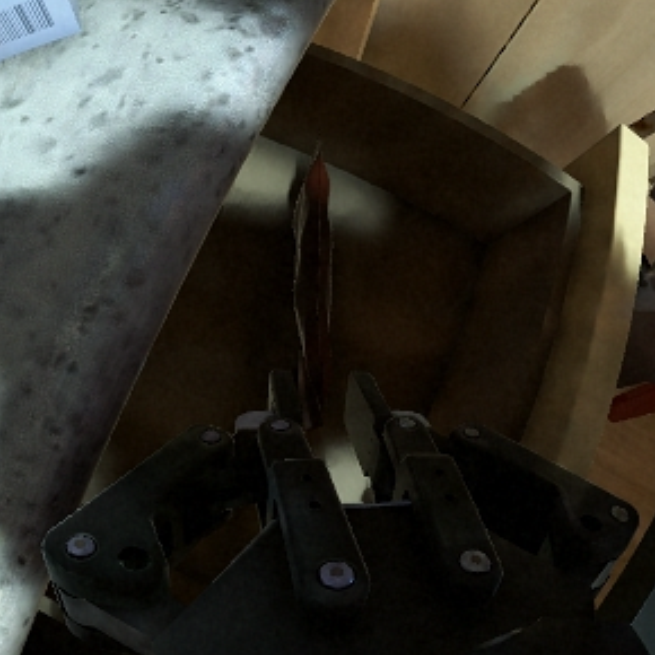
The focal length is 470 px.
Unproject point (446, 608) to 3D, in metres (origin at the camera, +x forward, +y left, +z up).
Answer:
(0.071, -0.023, -0.048)

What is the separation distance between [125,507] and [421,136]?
18.5 cm

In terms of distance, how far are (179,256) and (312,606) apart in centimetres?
8.0

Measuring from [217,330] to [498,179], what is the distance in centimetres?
15.3

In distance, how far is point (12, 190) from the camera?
92 mm

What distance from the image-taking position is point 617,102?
0.64m

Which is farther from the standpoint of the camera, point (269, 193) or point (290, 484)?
point (269, 193)

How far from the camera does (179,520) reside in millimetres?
98

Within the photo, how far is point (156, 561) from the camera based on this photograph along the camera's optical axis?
0.238 ft

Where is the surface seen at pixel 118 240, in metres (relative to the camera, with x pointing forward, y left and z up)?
(0.096, 0.045, 0.020)

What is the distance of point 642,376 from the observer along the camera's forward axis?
240 millimetres

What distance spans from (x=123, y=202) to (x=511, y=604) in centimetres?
11.5

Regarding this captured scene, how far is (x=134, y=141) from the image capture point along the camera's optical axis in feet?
0.32

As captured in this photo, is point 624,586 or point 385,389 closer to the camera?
point 624,586

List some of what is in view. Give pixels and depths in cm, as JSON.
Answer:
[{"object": "thin reddish-brown slab", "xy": [308, 297], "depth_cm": 19.4}]

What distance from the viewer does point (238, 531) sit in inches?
8.48

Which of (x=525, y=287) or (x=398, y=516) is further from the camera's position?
(x=525, y=287)

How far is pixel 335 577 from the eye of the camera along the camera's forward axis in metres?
0.07
